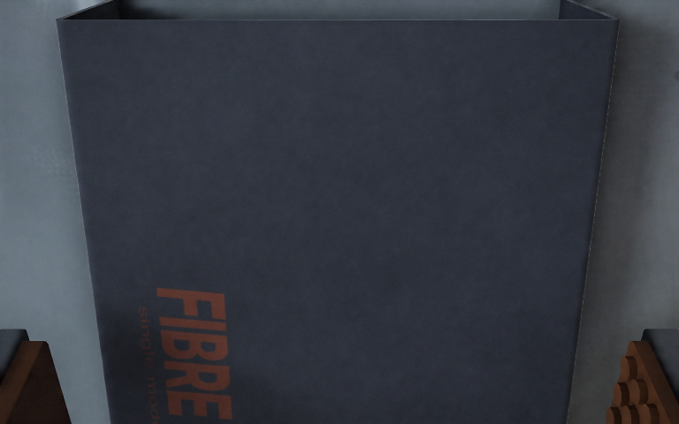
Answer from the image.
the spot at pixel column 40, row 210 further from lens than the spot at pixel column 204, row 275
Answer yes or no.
yes
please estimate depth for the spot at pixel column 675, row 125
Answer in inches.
about 5.0in
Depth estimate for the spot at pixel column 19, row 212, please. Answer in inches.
about 5.2in
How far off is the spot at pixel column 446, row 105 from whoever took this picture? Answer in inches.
about 3.8in
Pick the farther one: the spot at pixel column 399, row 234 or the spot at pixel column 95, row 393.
the spot at pixel column 95, row 393
